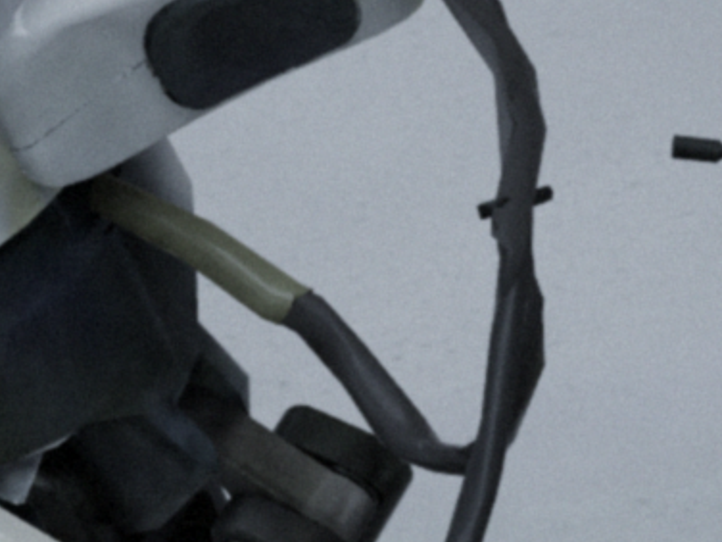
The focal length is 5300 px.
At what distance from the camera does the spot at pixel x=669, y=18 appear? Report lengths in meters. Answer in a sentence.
In camera coordinates, the spot at pixel x=669, y=18 has a depth of 1.490m.
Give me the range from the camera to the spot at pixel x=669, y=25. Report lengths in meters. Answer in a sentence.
The camera is separated from the spot at pixel x=669, y=25 by 1.485m.
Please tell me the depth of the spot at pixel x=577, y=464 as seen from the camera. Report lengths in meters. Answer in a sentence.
In this image, the depth of the spot at pixel x=577, y=464 is roughly 1.241m.
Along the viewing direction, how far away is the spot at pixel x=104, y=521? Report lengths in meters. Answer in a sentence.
Judging by eye, the spot at pixel x=104, y=521 is 0.872m from the camera.
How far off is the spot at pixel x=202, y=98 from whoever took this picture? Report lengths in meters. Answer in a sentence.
From the lens, the spot at pixel x=202, y=98 is about 0.782m away.
